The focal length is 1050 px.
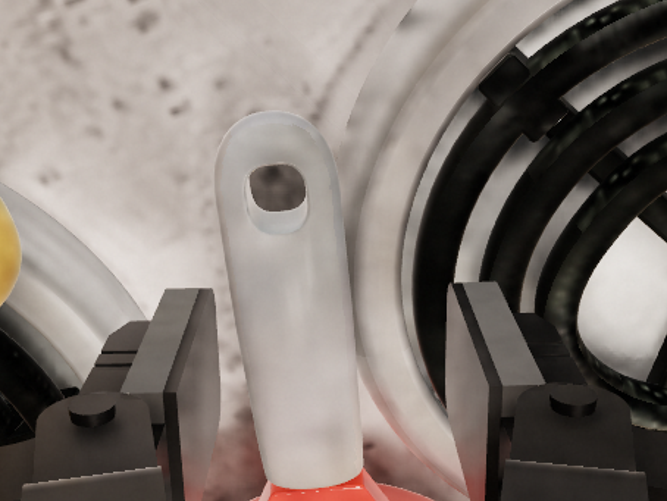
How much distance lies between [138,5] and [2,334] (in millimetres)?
61

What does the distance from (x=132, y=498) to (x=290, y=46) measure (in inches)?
3.80

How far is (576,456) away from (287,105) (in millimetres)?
88

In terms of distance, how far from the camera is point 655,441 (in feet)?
0.380

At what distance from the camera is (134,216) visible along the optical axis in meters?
0.183

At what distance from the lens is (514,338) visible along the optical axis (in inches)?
5.24

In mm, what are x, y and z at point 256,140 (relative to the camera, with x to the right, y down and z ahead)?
(-11, -16, 153)

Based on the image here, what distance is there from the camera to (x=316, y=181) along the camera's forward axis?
0.509ft

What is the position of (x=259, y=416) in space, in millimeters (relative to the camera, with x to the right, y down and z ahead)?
(-12, 27, 172)

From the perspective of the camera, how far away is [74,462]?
104 millimetres

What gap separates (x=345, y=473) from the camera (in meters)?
0.176

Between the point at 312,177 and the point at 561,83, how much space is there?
38 millimetres

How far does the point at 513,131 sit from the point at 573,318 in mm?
35

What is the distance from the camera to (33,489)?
0.090m

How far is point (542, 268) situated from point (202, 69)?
6.4cm

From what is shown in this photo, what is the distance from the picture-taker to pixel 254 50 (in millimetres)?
169

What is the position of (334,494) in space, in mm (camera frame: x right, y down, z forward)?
(0, 42, 182)

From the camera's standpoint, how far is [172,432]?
0.122 meters
